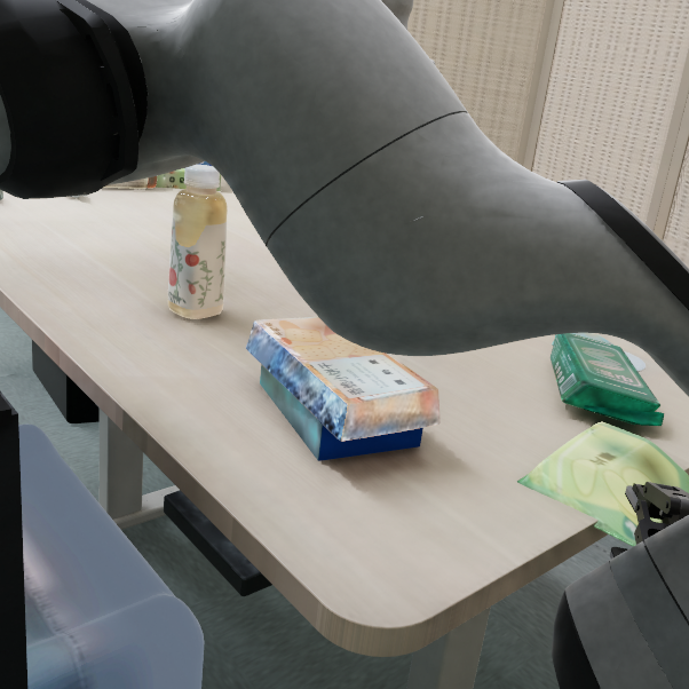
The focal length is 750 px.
(1) Estimate the actual length of the tea bottle at (191, 245). Reply in plain English.
Solution: 0.160 m end to end.
(2) Work out how far the orange biscuit package at (364, 402) is from the tea bottle at (191, 245). Reply in plain English.
Solution: It comes to 0.376 m.
(3) What's the grasp width for the tea bottle at (191, 245)? Reply in plain English.
Solution: Maybe 0.065 m.
